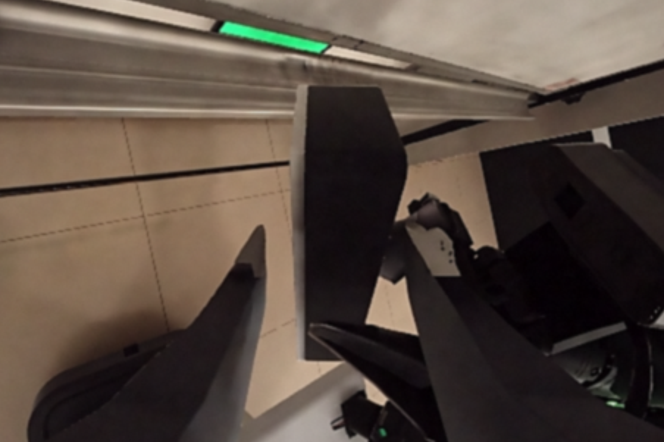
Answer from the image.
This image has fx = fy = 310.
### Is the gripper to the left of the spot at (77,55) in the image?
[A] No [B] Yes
A

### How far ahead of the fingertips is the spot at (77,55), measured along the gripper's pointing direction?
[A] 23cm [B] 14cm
B

